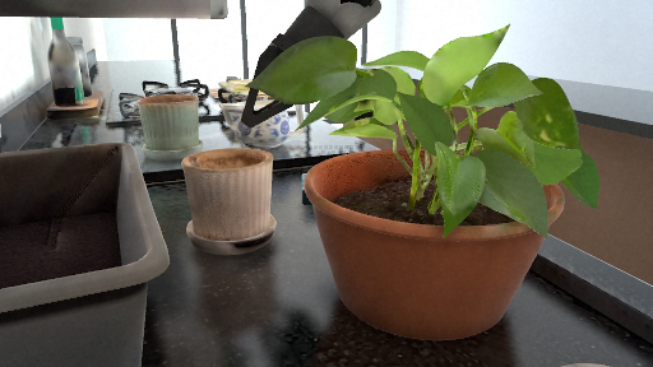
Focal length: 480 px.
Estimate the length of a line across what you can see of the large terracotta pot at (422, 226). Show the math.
Physical size ≈ 21.9 cm
Opposite edges: (389, 54), (504, 311)
Size in pixels = √((504 - 389)² + (311 - 54)²) = 282 px
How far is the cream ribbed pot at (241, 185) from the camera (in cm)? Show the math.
Physical size ≈ 8.8 cm
Opposite edges: (188, 203), (270, 199)
Size in pixels = √((270 - 188)² + (203 - 199)²) = 82 px
Distance = focal length × physical size / size in pixels = 480 × 8.8 / 82 = 51.5 cm
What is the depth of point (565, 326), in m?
0.395
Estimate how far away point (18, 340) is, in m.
0.262
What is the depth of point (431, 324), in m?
0.365
